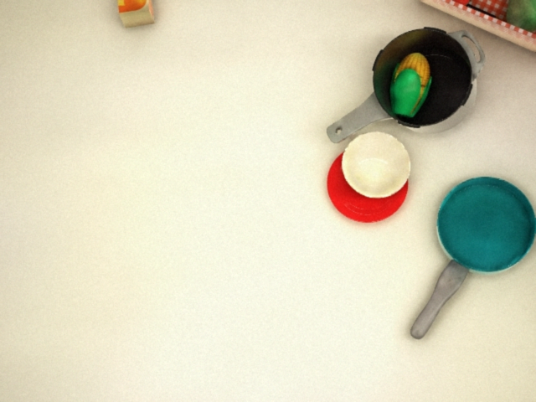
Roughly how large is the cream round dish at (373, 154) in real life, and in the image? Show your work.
True size ≈ 8.0 cm
Edges: (341, 164), (410, 164)
Size in pixels = 410 - 341 = 69 px
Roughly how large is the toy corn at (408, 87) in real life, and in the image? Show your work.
True size ≈ 7.8 cm
Edges: (399, 115), (420, 53)
Size in pixels = √((420 - 399)² + (115 - 53)²) = 65 px
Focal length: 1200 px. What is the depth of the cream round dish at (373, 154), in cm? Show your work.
Depth = focal length · true size / size in pixels = 1200 · 8.0 / 69 = 139.1 cm
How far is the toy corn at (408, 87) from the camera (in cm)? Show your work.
Depth = focal length · true size / size in pixels = 1200 · 7.8 / 65 = 144.0 cm
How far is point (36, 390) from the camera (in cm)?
141.0
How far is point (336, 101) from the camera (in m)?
1.471
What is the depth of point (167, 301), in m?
1.425
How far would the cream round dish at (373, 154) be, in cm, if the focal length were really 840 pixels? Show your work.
Depth = focal length · true size / size in pixels = 840 · 8.0 / 69 = 97.4 cm
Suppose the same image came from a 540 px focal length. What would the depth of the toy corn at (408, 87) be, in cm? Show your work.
Depth = focal length · true size / size in pixels = 540 · 7.8 / 65 = 64.8 cm
